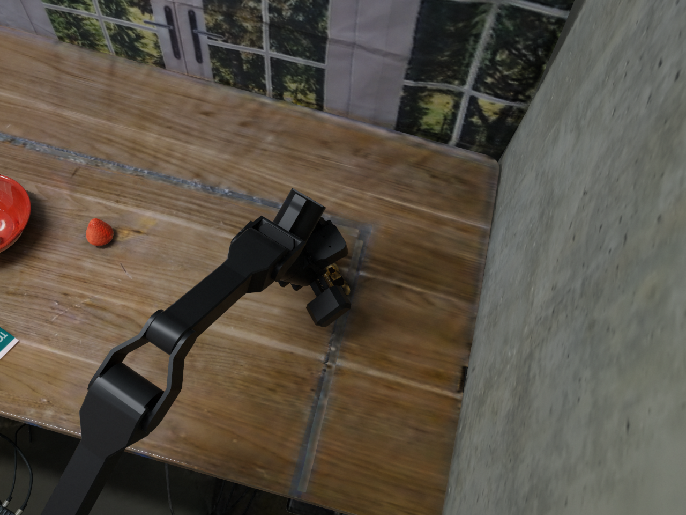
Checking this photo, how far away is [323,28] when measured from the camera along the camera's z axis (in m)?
1.14

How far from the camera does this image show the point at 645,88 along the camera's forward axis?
654mm

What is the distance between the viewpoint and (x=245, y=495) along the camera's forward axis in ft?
5.70

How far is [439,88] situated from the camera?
121.5 centimetres

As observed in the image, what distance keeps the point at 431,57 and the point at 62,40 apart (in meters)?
0.77

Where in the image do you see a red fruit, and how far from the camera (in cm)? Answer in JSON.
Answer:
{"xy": [97, 227], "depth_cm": 105.5}

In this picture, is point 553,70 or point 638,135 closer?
point 638,135

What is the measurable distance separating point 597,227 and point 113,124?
0.93 m

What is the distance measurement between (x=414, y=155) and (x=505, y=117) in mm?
191

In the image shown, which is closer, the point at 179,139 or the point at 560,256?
the point at 560,256

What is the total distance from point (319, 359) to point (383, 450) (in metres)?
0.18

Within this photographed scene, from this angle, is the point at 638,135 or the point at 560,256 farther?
the point at 560,256

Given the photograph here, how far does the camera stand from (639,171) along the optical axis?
0.60 meters

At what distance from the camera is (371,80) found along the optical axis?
121.7cm

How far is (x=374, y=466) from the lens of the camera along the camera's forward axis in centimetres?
96.0

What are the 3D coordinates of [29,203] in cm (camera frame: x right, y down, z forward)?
(-52.2, -9.0, 105.1)

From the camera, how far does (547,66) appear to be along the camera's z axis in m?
1.16

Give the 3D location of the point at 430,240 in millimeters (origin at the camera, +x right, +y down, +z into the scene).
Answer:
(162, -31, 1174)
